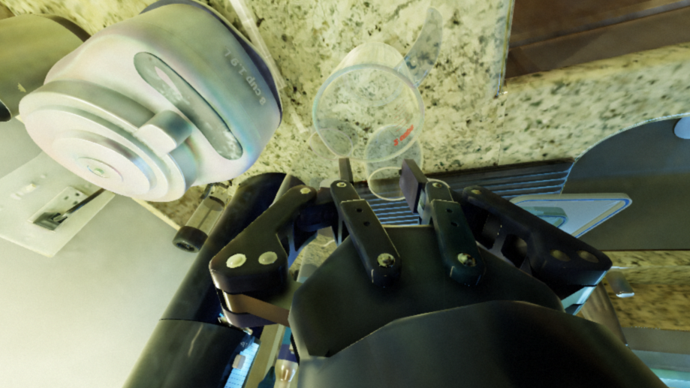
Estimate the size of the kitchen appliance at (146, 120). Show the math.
Physical span ≈ 25.7 cm
Edge pixels: (87, 180), (237, 30)
Span in pixels = √((237 − 87)² + (180 − 30)²) = 212 px
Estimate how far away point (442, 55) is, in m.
0.302
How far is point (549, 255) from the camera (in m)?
0.085
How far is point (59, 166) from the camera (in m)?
0.380
